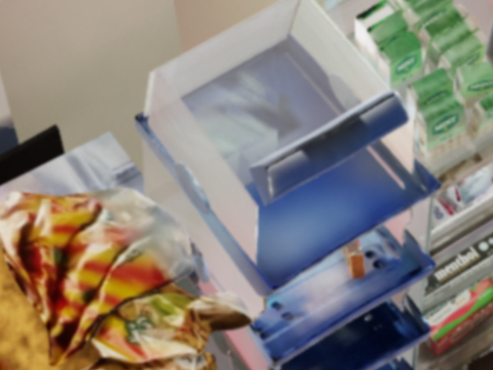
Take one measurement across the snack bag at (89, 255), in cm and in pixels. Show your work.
Real span ≈ 13.6 cm
Edge pixels: (18, 285), (176, 219)
Span in the image = √((176 − 18)² + (285 − 219)²) = 171 px
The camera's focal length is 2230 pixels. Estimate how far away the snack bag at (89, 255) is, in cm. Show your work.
Depth = focal length × real span ÷ span in the image = 2230 × 13.6 ÷ 171 = 177.4 cm
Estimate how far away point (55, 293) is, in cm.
175.7
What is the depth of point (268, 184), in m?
1.57
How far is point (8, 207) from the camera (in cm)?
177.3
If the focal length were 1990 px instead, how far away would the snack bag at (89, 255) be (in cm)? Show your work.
Depth = focal length × real span ÷ span in the image = 1990 × 13.6 ÷ 171 = 158.3 cm
